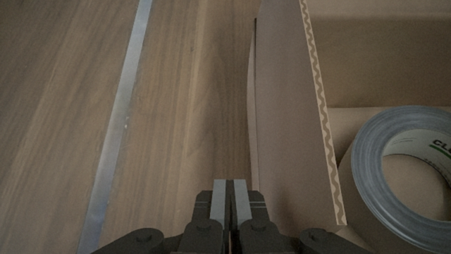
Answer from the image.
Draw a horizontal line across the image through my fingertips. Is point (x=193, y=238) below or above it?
Below.

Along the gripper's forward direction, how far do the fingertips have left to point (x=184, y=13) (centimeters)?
~37.7 centimeters.

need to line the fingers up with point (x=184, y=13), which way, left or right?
Left.

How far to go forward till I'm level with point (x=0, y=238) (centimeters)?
~16.1 centimeters.

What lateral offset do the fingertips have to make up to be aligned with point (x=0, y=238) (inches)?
8.4 inches left.

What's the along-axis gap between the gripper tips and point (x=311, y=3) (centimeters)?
~16.9 centimeters.

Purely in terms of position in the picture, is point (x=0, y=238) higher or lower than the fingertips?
Lower.

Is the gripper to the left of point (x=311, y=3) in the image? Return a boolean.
True

